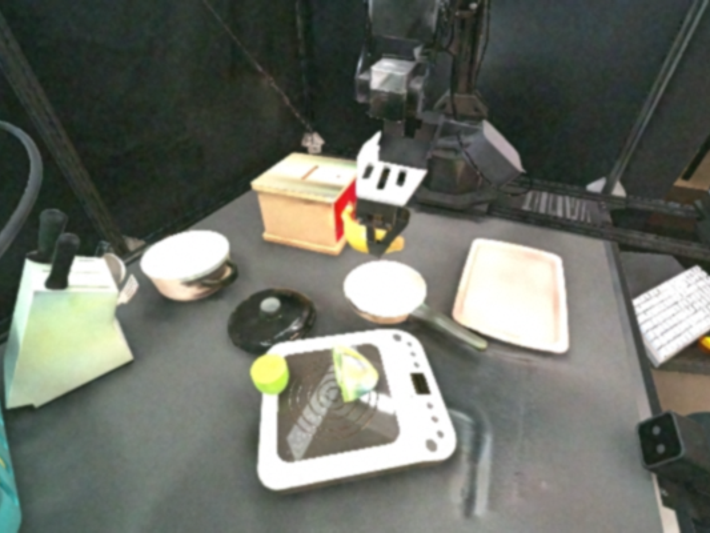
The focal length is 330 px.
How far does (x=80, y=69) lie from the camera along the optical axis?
44.9 cm

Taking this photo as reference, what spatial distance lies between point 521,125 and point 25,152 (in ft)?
2.896

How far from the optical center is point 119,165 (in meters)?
0.524

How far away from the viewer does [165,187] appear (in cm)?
60.4

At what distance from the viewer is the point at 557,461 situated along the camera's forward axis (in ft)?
1.021

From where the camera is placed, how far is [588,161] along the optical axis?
72.4 cm

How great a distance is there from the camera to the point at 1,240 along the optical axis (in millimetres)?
74

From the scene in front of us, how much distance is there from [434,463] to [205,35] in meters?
0.738

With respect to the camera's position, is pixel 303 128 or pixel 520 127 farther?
pixel 303 128

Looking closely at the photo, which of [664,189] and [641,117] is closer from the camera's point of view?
[641,117]

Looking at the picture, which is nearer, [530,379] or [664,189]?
[530,379]

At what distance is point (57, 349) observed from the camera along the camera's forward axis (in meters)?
0.345

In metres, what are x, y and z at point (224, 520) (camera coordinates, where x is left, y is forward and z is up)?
(0.109, 0.283, -0.214)

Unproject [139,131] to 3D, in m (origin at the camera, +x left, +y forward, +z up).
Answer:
(0.340, 0.537, 0.214)

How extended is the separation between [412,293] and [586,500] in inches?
11.26

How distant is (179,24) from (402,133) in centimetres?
50.5

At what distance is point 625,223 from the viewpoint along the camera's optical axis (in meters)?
0.744

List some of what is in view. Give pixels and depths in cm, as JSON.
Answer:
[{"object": "toy knife block", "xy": [45, 363], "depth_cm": 34.4}, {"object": "white pan", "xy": [373, 301], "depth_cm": 47.7}, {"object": "white pot", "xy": [193, 264], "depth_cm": 54.7}, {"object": "keyboard", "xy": [693, 295], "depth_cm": 80.7}, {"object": "black pot lid", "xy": [273, 316], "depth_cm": 43.1}, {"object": "tray", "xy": [524, 315], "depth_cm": 45.3}]
